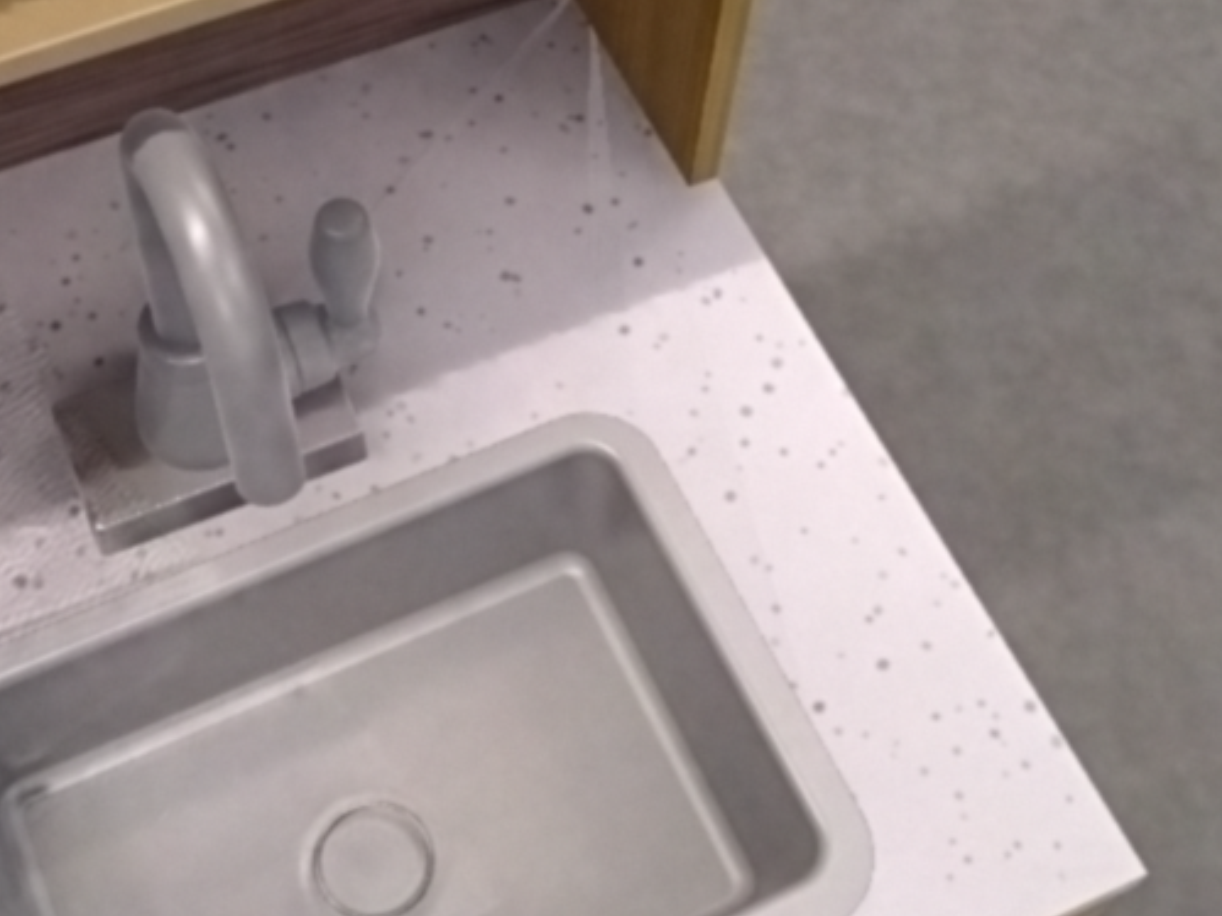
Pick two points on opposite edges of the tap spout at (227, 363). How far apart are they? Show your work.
Physical size: about 10.8 cm
Edge pixels: (143, 110), (275, 506)
Size in the image = sqrt((275 - 143)^2 + (506 - 110)^2) = 417 px
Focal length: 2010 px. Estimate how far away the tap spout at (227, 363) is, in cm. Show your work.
Distance = focal length * physical size / size in the image = 2010 * 10.8 / 417 = 52.1 cm
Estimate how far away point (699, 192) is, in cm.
73.6
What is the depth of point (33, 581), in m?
0.64
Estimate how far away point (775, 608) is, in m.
0.64
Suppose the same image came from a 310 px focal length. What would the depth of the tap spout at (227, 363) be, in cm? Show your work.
Distance = focal length * physical size / size in the image = 310 * 10.8 / 417 = 8.0 cm
